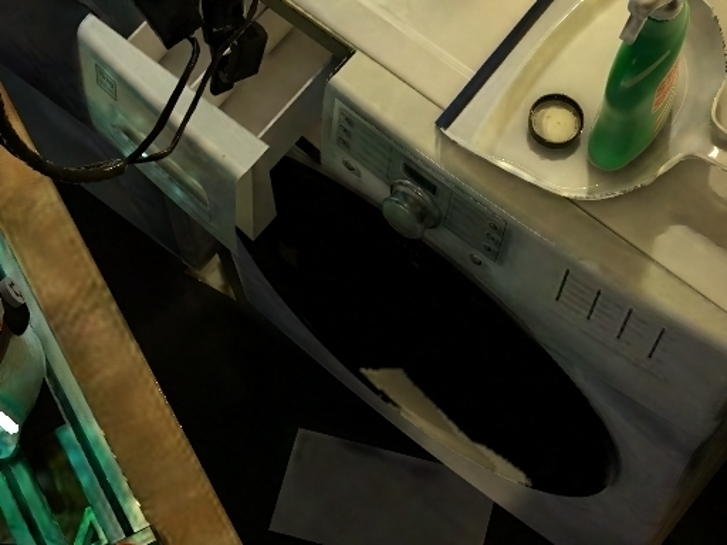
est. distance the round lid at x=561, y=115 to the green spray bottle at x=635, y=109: 0.12 meters.
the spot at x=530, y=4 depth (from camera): 1.68 meters.
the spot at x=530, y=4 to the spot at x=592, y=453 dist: 0.48 meters.
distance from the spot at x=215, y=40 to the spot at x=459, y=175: 0.26 meters.
